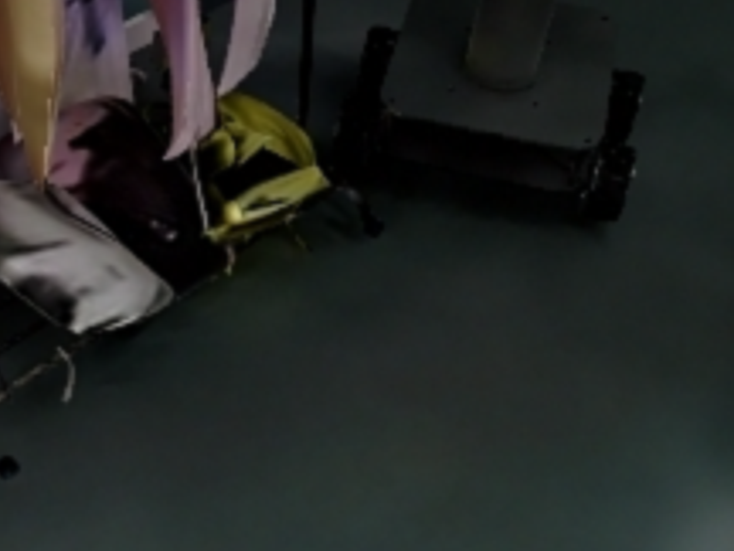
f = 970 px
Prompt: please estimate depth for the surface at <535, 8>
Give it in m. Just the number.
Response: 2.09

Prompt: I want to know how far the surface at <701, 498> is from the camera. Give it in m. Just the number.
Response: 2.02

Prompt: The surface at <640, 158>: less than 2 m from camera? Reply YES or NO.
Response: NO

Prompt: The surface at <11, 52> is how far from the camera in m? Just the number.
Response: 1.32

